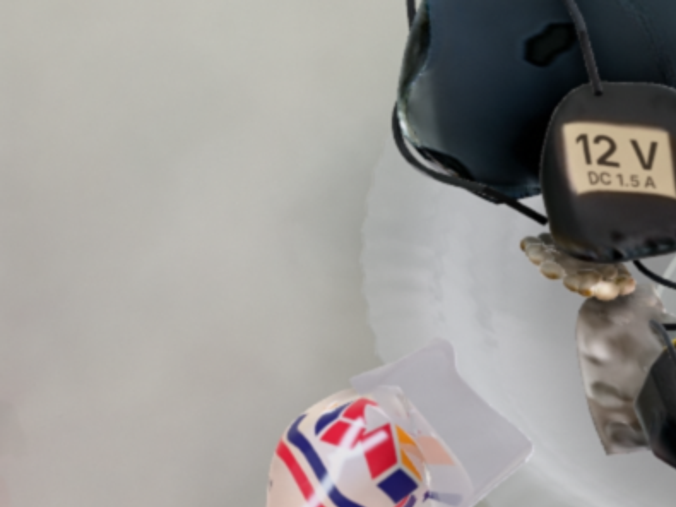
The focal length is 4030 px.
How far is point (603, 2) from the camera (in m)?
1.912
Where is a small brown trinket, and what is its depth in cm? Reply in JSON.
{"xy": [587, 286], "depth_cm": 185.7}
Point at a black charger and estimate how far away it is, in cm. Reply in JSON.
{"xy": [610, 197], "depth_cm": 186.7}
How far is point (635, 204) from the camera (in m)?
1.868
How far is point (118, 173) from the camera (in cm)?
198.6
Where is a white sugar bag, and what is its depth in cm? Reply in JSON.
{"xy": [368, 480], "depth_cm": 173.8}
